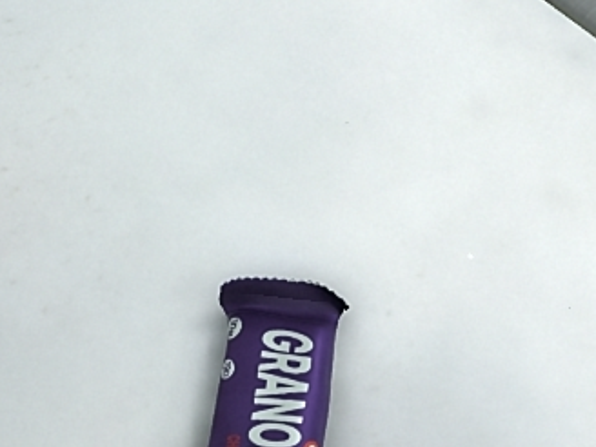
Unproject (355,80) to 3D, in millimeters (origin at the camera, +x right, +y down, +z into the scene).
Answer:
(28, -61, 290)

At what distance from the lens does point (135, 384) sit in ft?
0.78

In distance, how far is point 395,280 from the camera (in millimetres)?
240

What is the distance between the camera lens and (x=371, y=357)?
0.23m

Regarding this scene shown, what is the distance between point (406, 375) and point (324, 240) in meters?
0.06

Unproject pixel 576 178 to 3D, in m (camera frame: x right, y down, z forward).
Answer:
(0.117, -0.018, 0.249)

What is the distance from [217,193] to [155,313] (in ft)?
0.18

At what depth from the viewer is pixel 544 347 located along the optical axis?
0.713 feet

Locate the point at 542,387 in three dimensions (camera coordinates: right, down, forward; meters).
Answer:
(0.089, 0.060, 0.210)

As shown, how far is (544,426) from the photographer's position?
0.667ft

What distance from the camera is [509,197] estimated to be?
0.25 metres

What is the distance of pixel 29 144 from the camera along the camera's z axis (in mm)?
298

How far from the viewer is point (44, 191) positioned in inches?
11.21

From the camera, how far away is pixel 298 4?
0.32 metres
